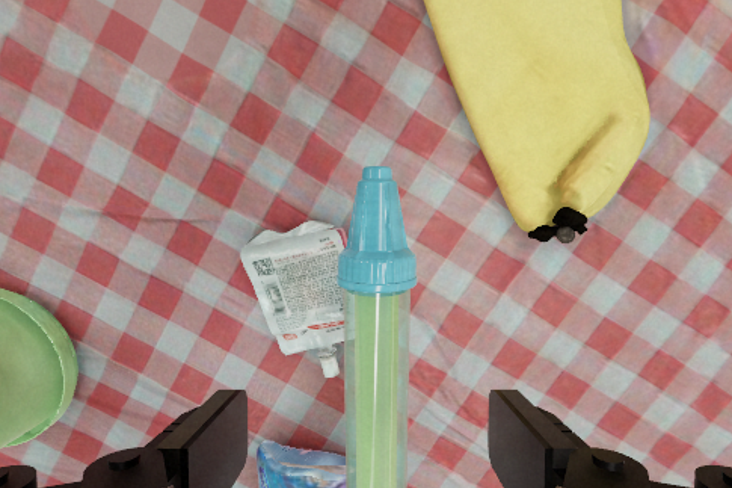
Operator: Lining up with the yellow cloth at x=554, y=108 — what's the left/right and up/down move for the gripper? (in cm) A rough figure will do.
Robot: right 14 cm, up 16 cm
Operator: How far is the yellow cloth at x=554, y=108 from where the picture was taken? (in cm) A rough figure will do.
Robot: 32 cm
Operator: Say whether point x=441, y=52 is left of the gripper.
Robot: no
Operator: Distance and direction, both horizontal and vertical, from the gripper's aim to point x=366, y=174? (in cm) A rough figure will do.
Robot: left 0 cm, up 8 cm
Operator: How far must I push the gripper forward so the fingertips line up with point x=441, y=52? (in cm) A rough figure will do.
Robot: 21 cm
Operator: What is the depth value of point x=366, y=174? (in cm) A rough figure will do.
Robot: 15 cm
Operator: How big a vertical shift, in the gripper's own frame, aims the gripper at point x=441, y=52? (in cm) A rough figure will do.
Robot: up 20 cm
